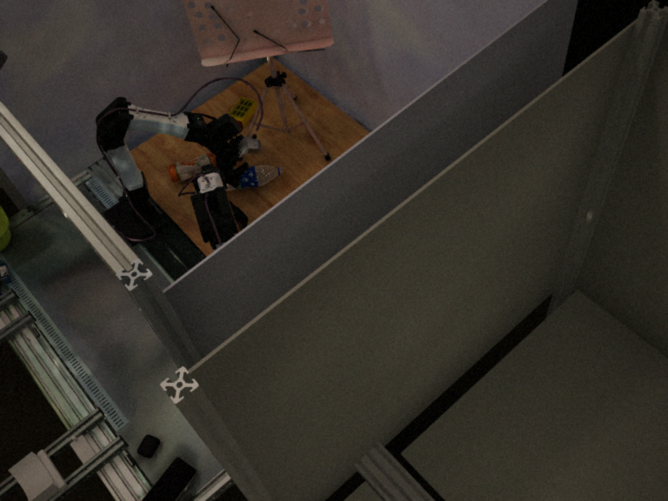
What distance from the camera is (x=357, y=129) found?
2.491 metres

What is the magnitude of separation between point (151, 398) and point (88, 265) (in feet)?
1.742

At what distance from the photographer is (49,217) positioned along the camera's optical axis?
2.406 meters

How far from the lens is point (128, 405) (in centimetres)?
200.3

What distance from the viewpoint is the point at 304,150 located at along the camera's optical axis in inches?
96.92

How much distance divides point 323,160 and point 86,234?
1418 mm

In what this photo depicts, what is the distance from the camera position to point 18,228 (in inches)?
94.27

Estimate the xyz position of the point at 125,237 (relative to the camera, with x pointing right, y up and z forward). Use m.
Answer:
(-0.668, 0.040, 2.306)

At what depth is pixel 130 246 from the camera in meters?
2.307

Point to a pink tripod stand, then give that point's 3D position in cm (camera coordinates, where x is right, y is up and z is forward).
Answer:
(276, 18), at (-16.4, 65.9, 204.5)

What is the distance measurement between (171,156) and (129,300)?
0.577m

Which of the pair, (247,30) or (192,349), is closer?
(192,349)

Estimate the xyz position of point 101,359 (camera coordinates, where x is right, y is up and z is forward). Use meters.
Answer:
(-0.676, -0.317, 2.092)

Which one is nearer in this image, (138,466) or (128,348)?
(138,466)

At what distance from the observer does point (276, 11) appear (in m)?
2.027

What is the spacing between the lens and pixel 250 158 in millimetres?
2464

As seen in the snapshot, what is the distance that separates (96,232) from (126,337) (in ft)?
3.598

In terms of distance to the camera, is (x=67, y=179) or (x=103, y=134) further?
(x=103, y=134)
